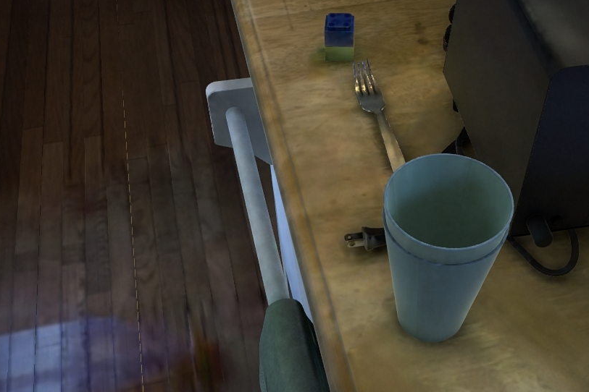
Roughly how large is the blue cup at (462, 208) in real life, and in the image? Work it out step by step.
Physical size ~ 8.8 cm
Edge pixels: (384, 208), (513, 208)
Apparent size = 513 - 384 = 129 px
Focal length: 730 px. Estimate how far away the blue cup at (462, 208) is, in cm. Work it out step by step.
Distance = focal length * physical size / apparent size = 730 * 8.8 / 129 = 49.8 cm
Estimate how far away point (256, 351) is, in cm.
161.7
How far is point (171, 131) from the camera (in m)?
2.07
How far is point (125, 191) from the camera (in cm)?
192.7
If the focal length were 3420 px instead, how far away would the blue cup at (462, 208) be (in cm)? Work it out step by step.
Distance = focal length * physical size / apparent size = 3420 * 8.8 / 129 = 233.3 cm
